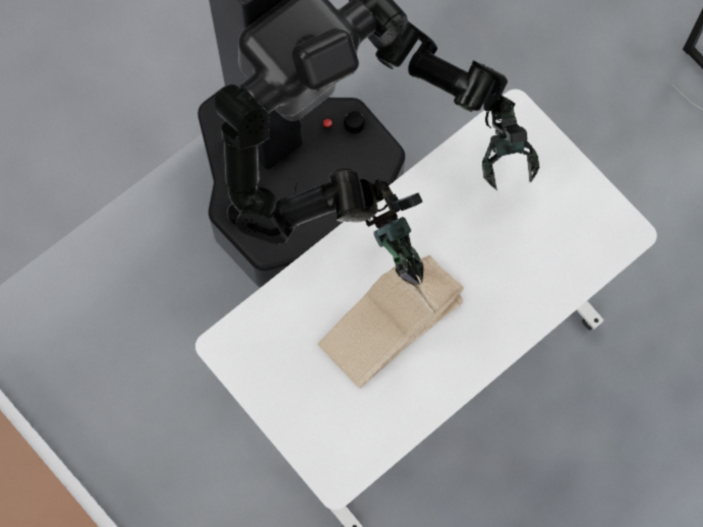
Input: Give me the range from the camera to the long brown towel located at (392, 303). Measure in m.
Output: 4.10 m
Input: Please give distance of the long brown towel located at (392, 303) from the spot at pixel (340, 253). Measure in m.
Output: 0.27 m
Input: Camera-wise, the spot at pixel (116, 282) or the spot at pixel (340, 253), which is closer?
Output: The spot at pixel (340, 253)
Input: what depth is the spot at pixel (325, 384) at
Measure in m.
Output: 4.18 m
